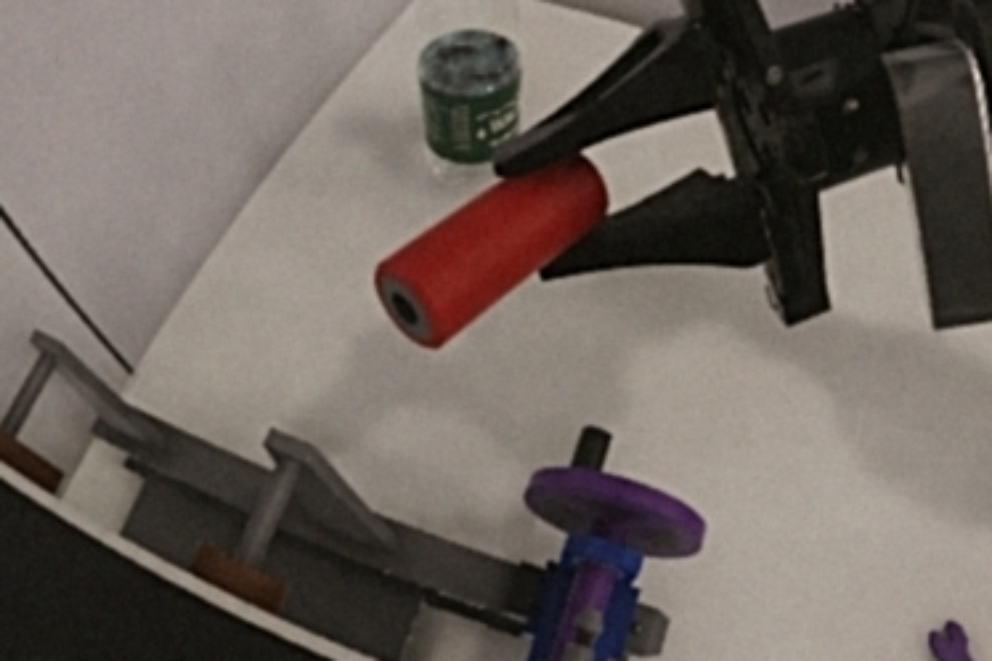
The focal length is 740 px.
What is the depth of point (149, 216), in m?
0.34
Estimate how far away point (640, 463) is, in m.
0.37
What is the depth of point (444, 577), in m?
0.29
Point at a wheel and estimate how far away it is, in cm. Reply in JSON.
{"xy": [629, 524], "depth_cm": 26.9}
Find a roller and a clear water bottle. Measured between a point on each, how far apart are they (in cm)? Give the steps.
Roller: pixel (521, 221), depth ~ 21.2 cm
Clear water bottle: pixel (462, 41), depth ~ 34.6 cm
Gap in the image plane ~ 11.9 cm
Depth gap = 34.6 - 21.2 = 13.4 cm
Distance = sqrt(gap in the image plane**2 + depth gap**2) = sqrt(11.9**2 + 13.4**2) = 17.9 cm
